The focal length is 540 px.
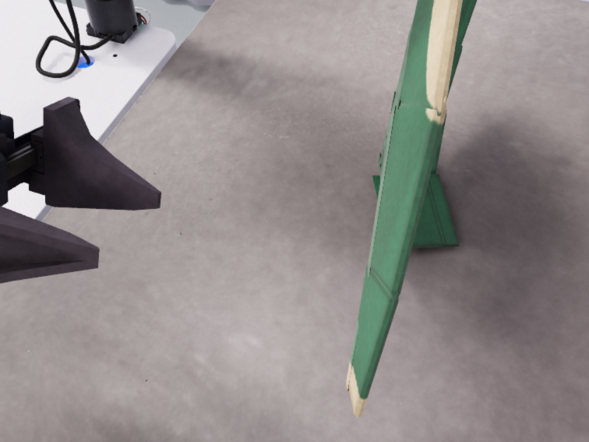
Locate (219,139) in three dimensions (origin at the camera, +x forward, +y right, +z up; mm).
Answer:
(633, -88, 95)

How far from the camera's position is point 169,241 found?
551mm

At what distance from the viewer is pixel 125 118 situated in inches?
25.59

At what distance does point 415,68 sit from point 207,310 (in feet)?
1.087

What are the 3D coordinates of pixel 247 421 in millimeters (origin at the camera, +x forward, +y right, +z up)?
(452, -39, -165)

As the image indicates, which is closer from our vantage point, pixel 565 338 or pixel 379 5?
pixel 565 338

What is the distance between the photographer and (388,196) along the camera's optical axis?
10.44 inches

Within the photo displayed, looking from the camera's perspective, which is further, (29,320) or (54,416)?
(29,320)

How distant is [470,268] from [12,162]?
41.7cm

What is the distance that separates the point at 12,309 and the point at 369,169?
0.389 metres

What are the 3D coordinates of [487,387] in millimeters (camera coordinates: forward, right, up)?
(472, 166, -143)

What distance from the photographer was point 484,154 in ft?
2.058

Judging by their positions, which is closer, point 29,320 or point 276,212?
point 29,320

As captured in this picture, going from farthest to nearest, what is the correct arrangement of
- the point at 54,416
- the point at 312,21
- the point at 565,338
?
the point at 312,21 > the point at 565,338 > the point at 54,416

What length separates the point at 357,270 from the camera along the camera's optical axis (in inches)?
21.11

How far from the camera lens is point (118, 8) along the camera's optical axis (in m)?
0.684

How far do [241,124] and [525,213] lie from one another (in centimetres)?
33.4

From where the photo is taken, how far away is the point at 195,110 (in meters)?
0.661

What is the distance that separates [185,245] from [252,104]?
0.214 meters

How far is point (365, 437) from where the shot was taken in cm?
44.6

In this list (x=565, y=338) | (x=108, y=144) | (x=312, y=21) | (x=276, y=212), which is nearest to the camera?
(x=565, y=338)

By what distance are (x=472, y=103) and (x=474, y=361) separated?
33.7 centimetres

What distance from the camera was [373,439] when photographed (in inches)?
17.55
